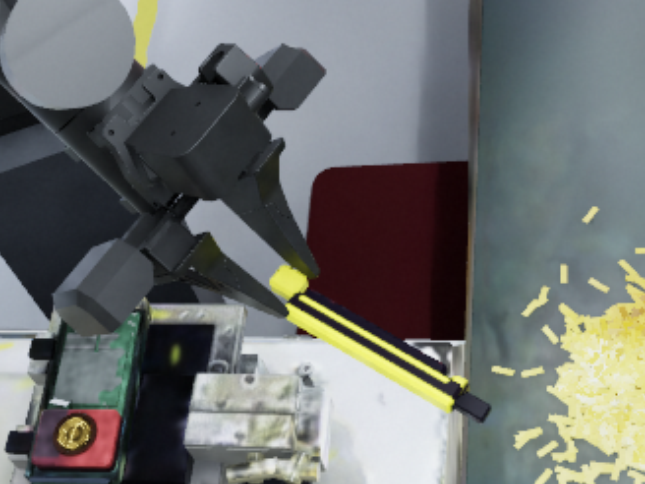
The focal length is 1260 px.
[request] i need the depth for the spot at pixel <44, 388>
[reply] 73.0 cm
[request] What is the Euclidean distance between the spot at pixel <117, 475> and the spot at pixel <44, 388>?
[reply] 7.5 cm
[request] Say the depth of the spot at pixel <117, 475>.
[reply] 69.4 cm
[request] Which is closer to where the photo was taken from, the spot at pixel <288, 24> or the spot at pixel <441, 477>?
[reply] the spot at pixel <441, 477>
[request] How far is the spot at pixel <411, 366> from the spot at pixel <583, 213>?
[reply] 28.7 cm
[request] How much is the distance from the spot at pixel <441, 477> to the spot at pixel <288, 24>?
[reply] 149.8 cm
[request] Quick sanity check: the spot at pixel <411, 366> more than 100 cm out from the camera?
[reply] no
